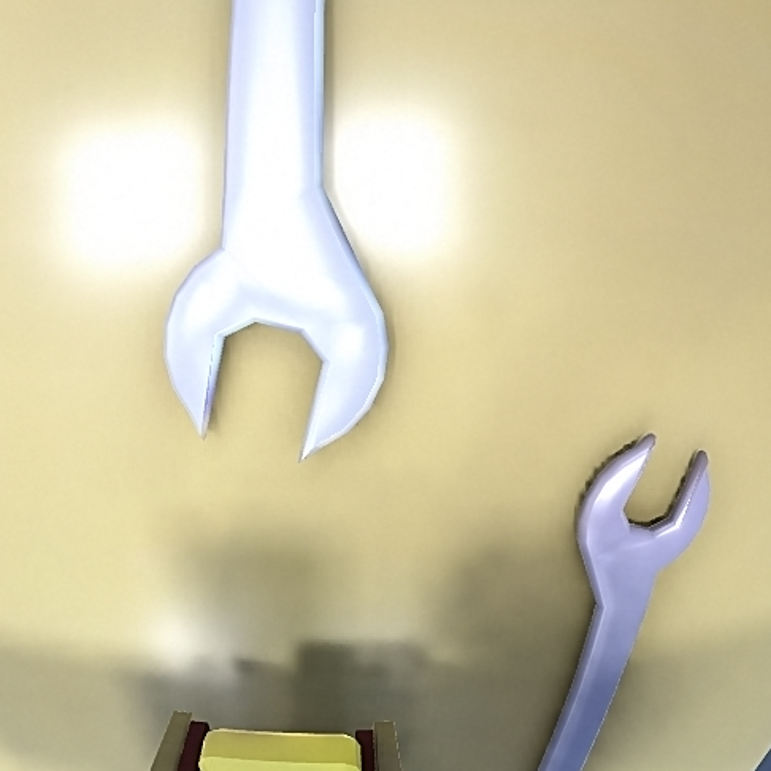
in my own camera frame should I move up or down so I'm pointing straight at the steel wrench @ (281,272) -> up
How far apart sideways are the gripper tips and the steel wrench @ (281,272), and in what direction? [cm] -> 0.2 cm right
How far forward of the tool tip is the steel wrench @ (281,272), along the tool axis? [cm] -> 1.5 cm
